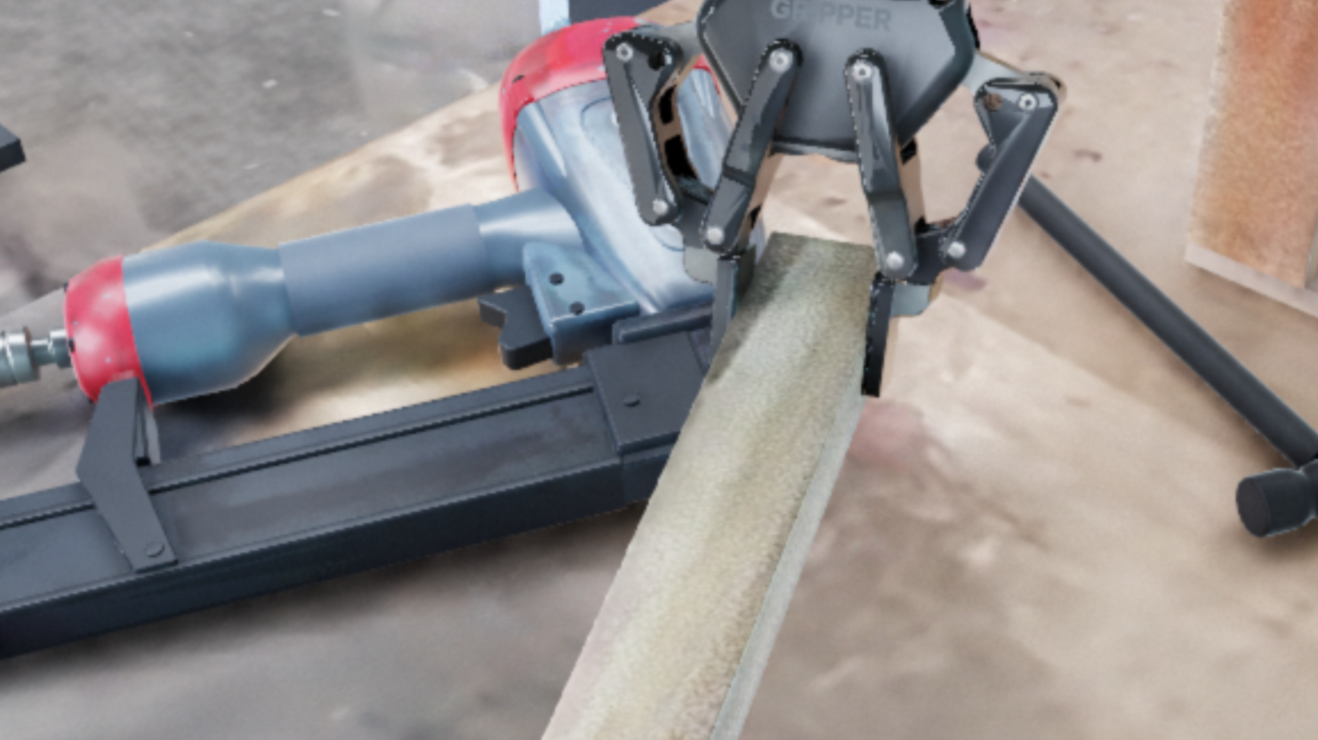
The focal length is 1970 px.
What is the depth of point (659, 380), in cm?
71.3
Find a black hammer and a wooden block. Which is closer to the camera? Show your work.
Black hammer: at (1280, 505), depth ≈ 67.4 cm
Wooden block: at (695, 629), depth ≈ 51.3 cm
Compare the depths: 51.3 < 67.4
Closer to the camera: wooden block
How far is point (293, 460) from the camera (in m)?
0.700
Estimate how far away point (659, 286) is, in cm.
74.3
